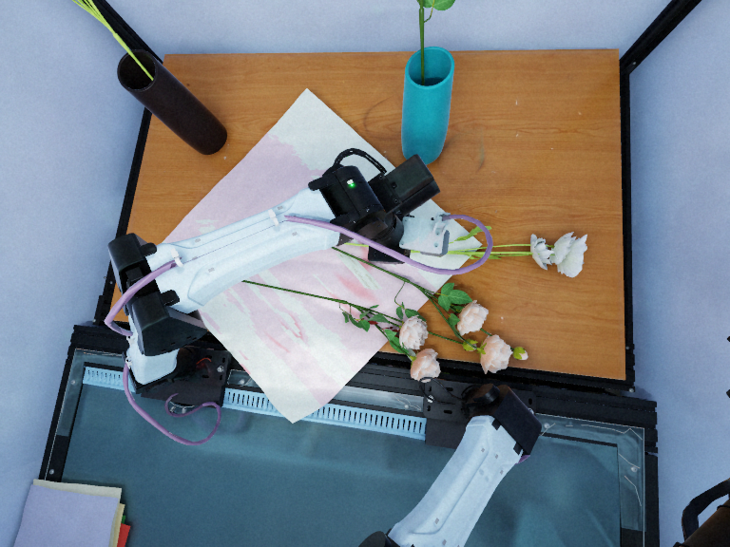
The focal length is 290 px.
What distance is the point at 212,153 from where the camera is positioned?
709 millimetres

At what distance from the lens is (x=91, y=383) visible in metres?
0.664

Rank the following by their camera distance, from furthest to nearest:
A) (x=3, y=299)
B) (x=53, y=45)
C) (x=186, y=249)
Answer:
(x=53, y=45), (x=3, y=299), (x=186, y=249)

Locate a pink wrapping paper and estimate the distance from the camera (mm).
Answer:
(317, 351), 604 mm

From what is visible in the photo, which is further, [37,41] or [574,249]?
[37,41]

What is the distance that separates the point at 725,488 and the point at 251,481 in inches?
26.91

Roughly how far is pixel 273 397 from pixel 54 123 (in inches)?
29.28

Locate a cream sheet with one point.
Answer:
[59, 486]

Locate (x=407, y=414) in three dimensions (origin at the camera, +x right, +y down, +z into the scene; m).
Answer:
(0.084, 0.280, 0.576)

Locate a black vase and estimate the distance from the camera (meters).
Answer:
(149, 93), 0.526 meters

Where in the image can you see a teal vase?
[416,122]

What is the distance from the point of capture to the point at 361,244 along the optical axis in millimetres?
623

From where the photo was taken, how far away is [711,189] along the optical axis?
18.92 inches

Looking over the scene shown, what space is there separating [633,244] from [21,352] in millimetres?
1312

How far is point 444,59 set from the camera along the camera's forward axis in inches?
18.00

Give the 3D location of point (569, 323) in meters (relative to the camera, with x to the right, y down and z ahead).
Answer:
(0.401, 0.098, 0.569)

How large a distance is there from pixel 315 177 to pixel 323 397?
480mm

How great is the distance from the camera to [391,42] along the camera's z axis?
2.285 feet

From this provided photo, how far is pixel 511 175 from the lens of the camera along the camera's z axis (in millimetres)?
624

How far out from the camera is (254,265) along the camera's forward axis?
29.9cm

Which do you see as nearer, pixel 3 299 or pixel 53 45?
pixel 3 299
